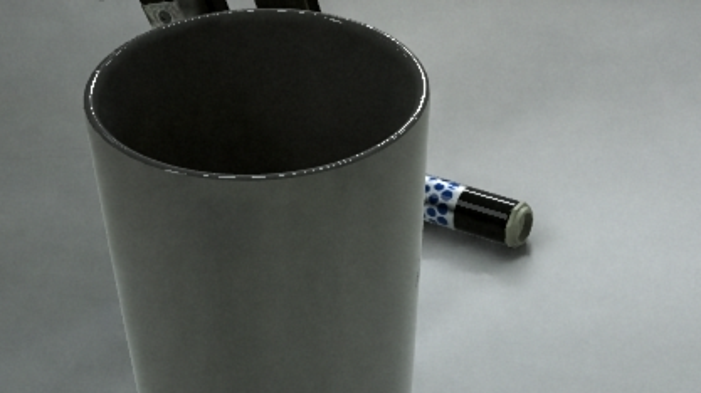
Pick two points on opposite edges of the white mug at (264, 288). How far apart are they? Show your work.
Actual size: about 7.5 cm
Opposite edges: (117, 288), (418, 288)
Size in pixels = 418 - 117 = 301 px
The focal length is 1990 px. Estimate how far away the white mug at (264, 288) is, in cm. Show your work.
Depth = focal length * actual size / size in pixels = 1990 * 7.5 / 301 = 49.6 cm
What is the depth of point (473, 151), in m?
0.706
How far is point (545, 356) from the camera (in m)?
0.612
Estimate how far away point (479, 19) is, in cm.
78.5
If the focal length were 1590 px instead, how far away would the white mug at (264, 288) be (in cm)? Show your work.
Depth = focal length * actual size / size in pixels = 1590 * 7.5 / 301 = 39.6 cm
